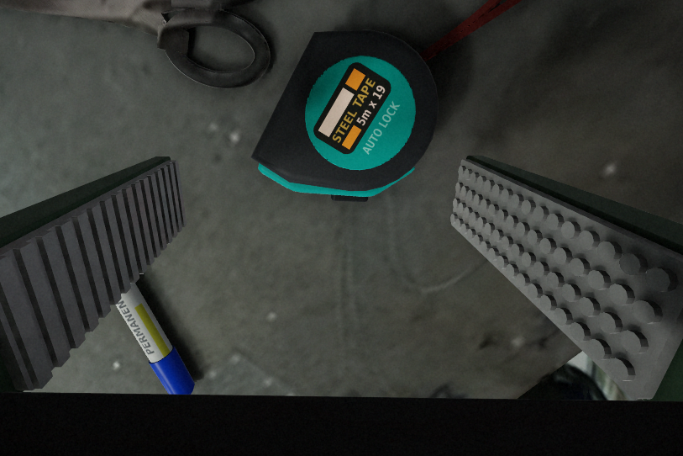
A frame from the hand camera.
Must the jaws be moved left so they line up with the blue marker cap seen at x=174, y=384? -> yes
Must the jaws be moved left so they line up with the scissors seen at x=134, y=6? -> yes
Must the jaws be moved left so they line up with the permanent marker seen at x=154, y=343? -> yes
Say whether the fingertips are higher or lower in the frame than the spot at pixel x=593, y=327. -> higher
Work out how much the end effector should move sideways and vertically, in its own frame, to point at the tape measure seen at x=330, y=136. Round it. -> right: 1 cm, up: 1 cm
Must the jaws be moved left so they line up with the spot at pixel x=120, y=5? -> yes
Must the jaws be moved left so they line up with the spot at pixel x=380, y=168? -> no
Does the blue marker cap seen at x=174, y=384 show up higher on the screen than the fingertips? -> no
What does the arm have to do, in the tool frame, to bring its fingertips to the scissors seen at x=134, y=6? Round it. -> left: 9 cm, up: 7 cm, forward: 8 cm
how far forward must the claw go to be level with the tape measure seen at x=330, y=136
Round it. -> roughly 4 cm
